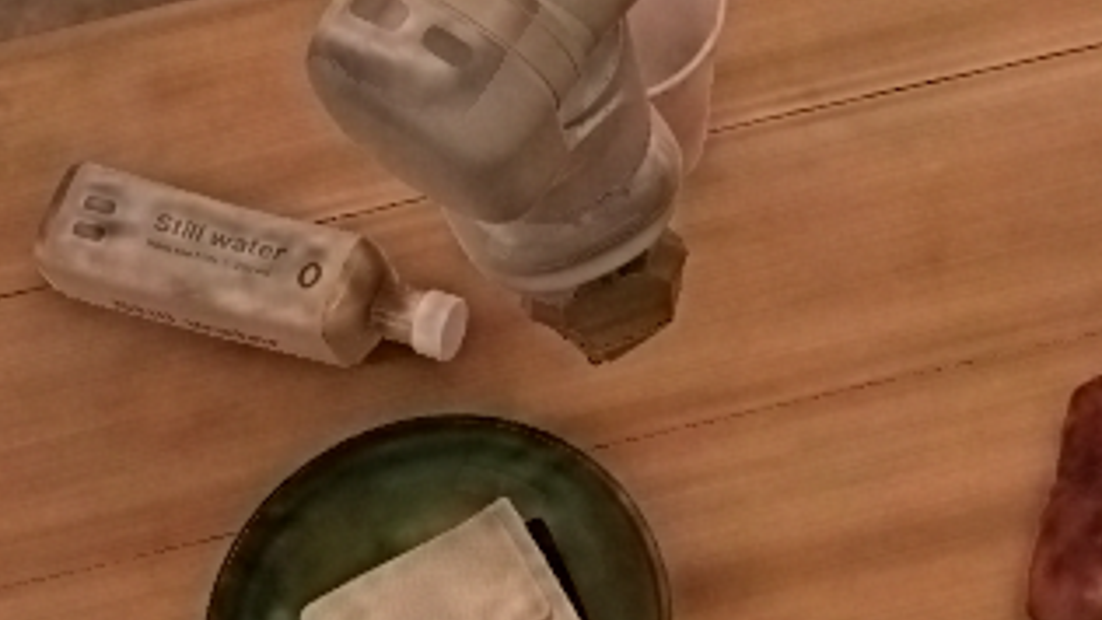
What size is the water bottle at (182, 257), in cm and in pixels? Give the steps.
Real size ≈ 18.6 cm
Edges: (41, 220), (412, 318)
Size in pixels = √((412 − 41)² + (318 − 220)²) = 384 px
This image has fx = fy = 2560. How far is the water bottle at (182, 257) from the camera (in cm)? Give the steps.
Distance = focal length × real size ÷ size in pixels = 2560 × 18.6 ÷ 384 = 124.0 cm
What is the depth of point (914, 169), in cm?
123.0
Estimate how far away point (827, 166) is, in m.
1.236
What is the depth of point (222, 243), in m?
1.193
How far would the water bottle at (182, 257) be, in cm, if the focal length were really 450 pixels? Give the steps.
Distance = focal length × real size ÷ size in pixels = 450 × 18.6 ÷ 384 = 21.8 cm
